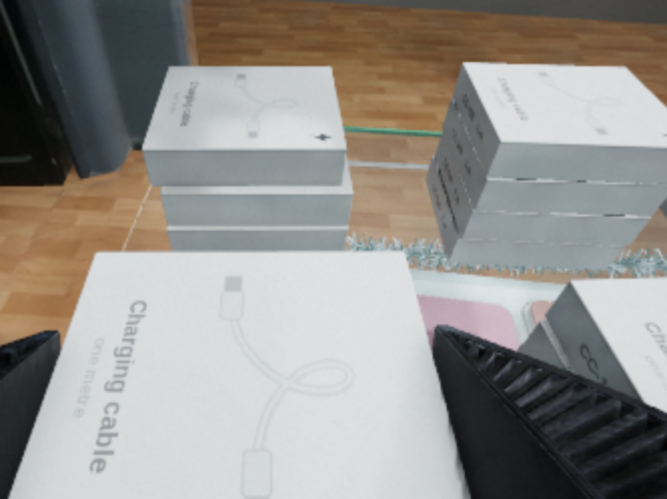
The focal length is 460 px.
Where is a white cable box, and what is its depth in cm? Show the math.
Location: (237, 201)
Edges: (166, 219), (353, 192)
Apparent size = √((353 - 166)² + (219 - 192)²) = 189 px
Real size ≈ 8.0 cm
Distance = focal length × real size / apparent size = 460 × 8.0 / 189 = 19.5 cm
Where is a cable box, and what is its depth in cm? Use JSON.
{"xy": [527, 221], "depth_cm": 21.6}
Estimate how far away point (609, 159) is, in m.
0.19
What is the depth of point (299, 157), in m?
0.18
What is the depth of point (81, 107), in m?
1.60
